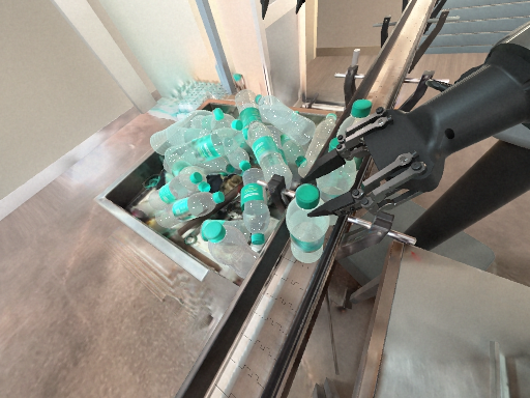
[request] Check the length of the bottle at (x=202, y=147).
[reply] I'd say 0.243 m.
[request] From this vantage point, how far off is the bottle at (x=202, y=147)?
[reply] That's 0.510 m.
